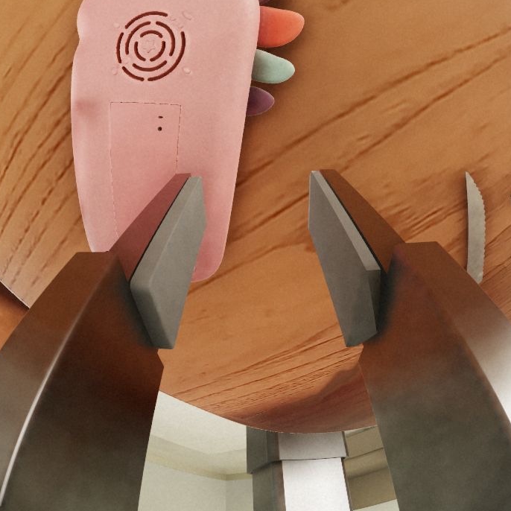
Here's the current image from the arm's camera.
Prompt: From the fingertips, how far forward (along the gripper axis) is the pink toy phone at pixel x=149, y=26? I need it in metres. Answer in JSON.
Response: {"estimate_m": 0.023}

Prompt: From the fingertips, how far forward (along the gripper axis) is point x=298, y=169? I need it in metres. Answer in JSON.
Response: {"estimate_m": 0.049}

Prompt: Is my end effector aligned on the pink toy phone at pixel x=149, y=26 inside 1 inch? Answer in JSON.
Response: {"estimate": false}

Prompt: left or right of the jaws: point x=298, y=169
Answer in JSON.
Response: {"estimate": "right"}

